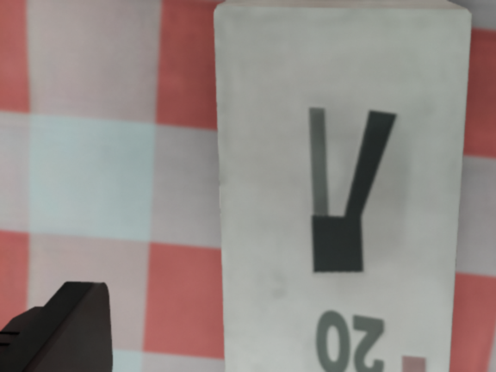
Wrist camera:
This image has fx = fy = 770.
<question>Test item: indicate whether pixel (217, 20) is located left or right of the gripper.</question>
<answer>Left.</answer>
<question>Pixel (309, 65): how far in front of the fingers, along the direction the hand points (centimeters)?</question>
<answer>4.5 centimetres.</answer>
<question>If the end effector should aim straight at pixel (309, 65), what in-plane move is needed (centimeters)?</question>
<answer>0.6 centimetres left / 4.5 centimetres up.</answer>
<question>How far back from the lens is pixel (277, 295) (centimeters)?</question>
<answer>20.0 centimetres.</answer>
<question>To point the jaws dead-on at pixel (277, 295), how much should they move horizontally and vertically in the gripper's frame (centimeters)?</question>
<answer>1.5 centimetres left / 1.4 centimetres down.</answer>
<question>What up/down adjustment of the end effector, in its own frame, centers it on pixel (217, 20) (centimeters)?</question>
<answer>5.6 centimetres up.</answer>
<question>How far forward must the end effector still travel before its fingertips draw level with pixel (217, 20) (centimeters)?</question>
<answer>4.5 centimetres.</answer>
